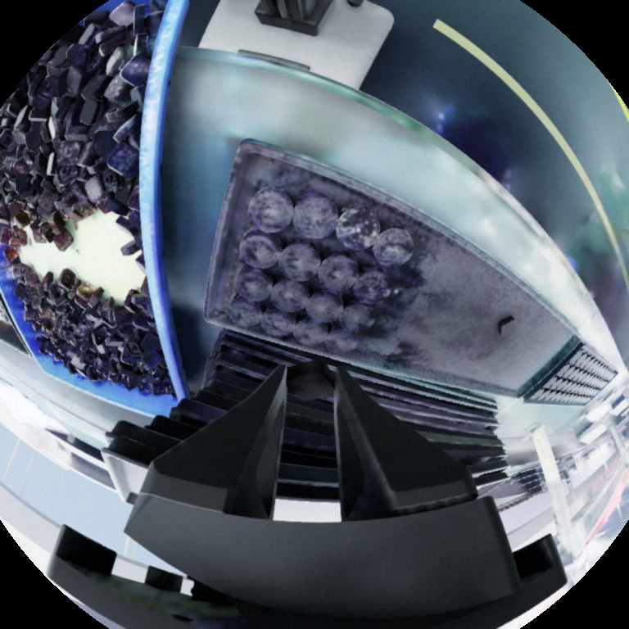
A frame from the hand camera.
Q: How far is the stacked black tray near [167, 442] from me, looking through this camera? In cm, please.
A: About 11.3 cm from the camera.
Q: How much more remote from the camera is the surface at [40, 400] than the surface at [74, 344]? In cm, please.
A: Roughly 28.2 cm.
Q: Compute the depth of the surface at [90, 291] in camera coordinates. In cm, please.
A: Roughly 20.8 cm from the viewpoint.
